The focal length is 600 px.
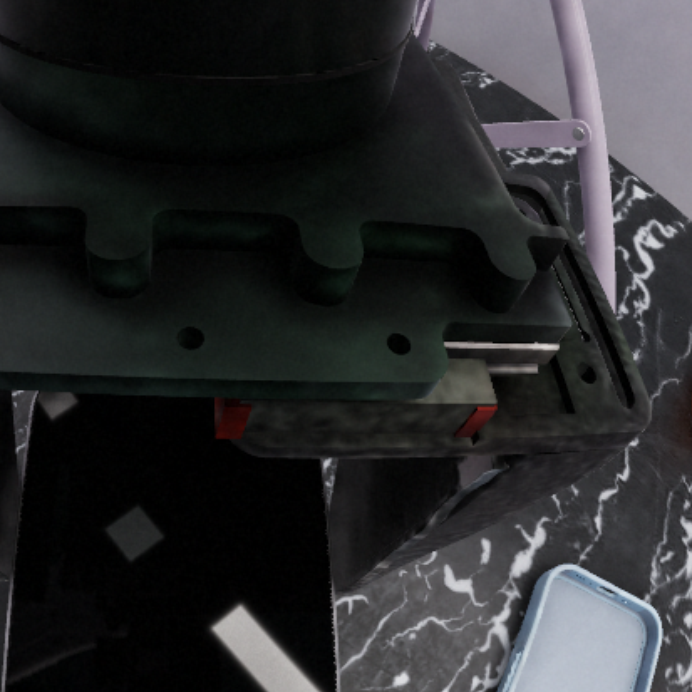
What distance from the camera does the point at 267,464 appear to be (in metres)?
0.138

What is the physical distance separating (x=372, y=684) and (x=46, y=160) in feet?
0.731

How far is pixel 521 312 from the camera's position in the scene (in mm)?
66

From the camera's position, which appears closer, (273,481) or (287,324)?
(287,324)

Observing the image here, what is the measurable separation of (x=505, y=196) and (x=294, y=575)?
0.305ft

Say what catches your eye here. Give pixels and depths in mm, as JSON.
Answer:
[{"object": "black phone", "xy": [158, 545], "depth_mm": 121}, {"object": "pale lilac music stand", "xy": [543, 134], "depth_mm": 236}, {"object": "blue phone case", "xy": [570, 627], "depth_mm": 241}]

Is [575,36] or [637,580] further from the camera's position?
[637,580]

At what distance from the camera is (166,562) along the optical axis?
120mm

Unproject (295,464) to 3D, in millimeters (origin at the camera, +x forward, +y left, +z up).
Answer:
(140, 11, -28)

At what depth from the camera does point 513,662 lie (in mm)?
223

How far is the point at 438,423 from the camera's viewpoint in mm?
67

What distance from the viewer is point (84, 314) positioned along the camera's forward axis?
51 mm

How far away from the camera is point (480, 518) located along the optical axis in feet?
0.320

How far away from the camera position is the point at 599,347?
0.084 meters

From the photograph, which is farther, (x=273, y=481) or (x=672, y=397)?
(x=672, y=397)

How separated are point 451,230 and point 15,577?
11.0cm

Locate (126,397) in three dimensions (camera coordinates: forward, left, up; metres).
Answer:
(0.137, 0.052, -0.013)

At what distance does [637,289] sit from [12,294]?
1.365ft
